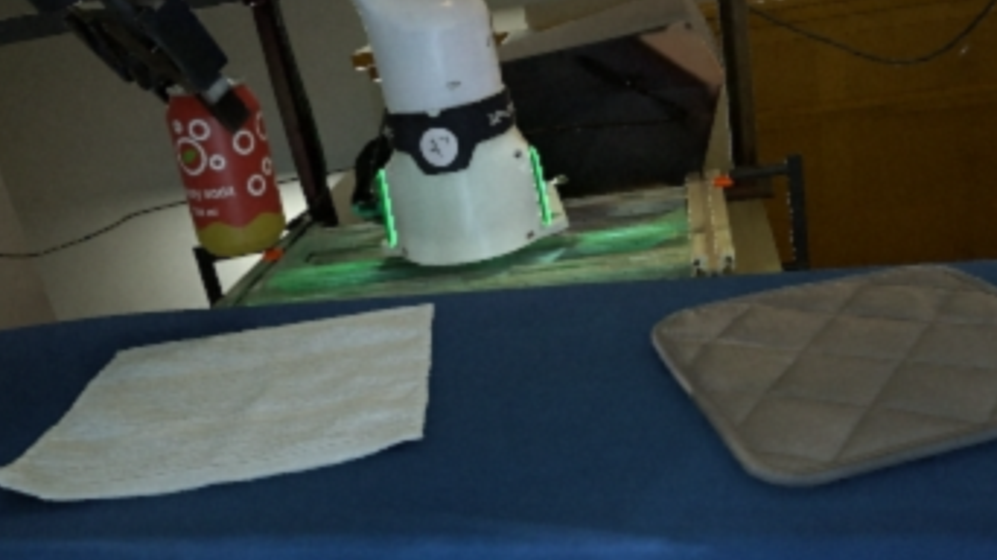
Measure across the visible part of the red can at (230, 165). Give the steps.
Physical size: about 6.2 cm
Opposite edges: (181, 177), (270, 156)
Apparent size = sqrt((270 - 181)^2 + (177 - 156)^2) = 91 px
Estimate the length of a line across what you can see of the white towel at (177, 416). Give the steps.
Physical size: about 23.4 cm
Opposite edges: (38, 437), (425, 379)
Apparent size = sqrt((425 - 38)^2 + (437 - 379)^2) = 391 px
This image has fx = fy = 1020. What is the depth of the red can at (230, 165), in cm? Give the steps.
Depth = focal length * physical size / apparent size = 1020 * 6.2 / 91 = 69.5 cm
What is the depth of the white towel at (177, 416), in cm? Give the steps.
Depth = focal length * physical size / apparent size = 1020 * 23.4 / 391 = 61.0 cm
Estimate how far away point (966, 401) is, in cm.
49.2
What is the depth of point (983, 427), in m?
0.473
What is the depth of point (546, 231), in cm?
97.0
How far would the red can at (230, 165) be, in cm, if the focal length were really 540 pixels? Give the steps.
Depth = focal length * physical size / apparent size = 540 * 6.2 / 91 = 36.8 cm
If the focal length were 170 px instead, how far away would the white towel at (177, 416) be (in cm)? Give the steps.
Depth = focal length * physical size / apparent size = 170 * 23.4 / 391 = 10.2 cm
